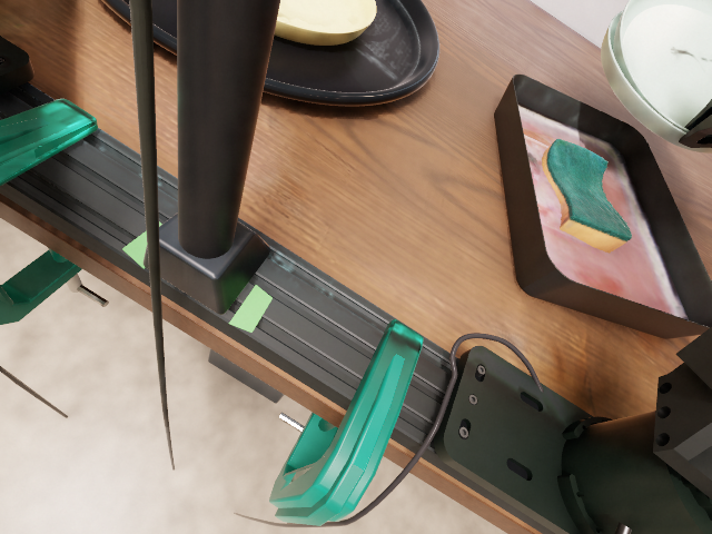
- What's the distance from my viewpoint to the green sponge located at 584,223? Give it in cm. No need to be exact. Spell it out.
- Thirty-five centimetres.
- Find the depth of point 580,57. Give it in cm. No need to be exact. Spell it out.
- Sixty-five centimetres.
- Is the separation between point 59,532 and the camera under 30 centimetres?
- No.
- Please compute the straight-line distance between the pale green dirty plate located at 662,130 and the green sponge located at 584,223. Give it in cm. No need to be exact. Spell it out.
- Twelve centimetres.
- Can you tell if the pale green dirty plate located at 662,130 is closer to the camera than point 626,308?
- No.
